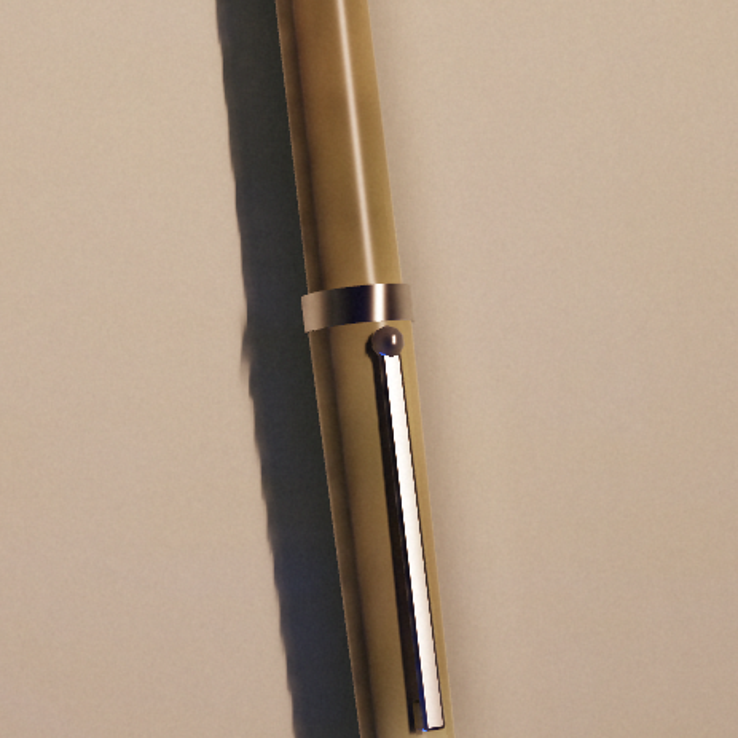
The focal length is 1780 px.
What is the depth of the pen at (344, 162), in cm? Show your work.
Physical size ≈ 1.0 cm
Edge pixels: (294, 168), (387, 158)
Size in pixels = √((387 - 294)² + (168 - 158)²) = 94 px
Depth = focal length × physical size / size in pixels = 1780 × 1.0 / 94 = 18.9 cm
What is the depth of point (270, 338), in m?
0.204
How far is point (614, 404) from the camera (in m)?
0.200
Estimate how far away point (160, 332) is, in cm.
20.4
